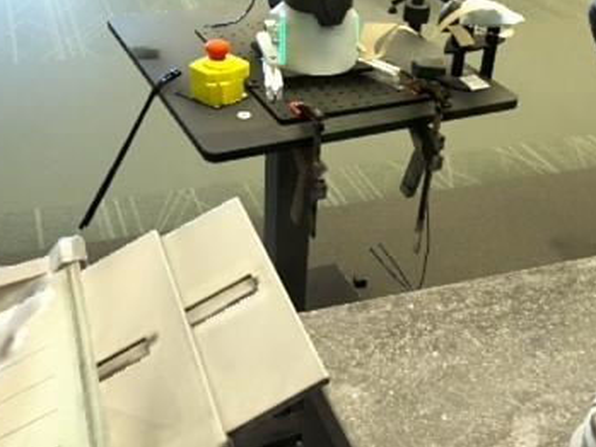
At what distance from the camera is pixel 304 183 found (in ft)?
4.30

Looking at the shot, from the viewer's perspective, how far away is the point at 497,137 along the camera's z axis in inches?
123.99

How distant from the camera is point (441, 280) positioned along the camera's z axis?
2.32 metres

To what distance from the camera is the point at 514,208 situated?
2.67 metres

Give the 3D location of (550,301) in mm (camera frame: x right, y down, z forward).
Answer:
(271, 83, 853)

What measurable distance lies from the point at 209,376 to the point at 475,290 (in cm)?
32.3

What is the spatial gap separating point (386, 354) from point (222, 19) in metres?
1.11

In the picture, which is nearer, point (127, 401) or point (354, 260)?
point (127, 401)

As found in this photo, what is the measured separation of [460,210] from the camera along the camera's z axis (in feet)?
8.68

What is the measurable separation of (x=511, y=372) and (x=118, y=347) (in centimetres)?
37.4

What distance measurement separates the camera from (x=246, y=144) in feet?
4.03

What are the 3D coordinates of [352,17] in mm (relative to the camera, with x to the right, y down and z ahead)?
(96, -361, 1384)

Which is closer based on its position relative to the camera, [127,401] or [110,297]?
[127,401]

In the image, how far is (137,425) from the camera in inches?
26.82

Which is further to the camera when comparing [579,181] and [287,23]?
[579,181]

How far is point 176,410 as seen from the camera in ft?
2.22

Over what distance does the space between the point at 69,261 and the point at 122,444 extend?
27.1cm
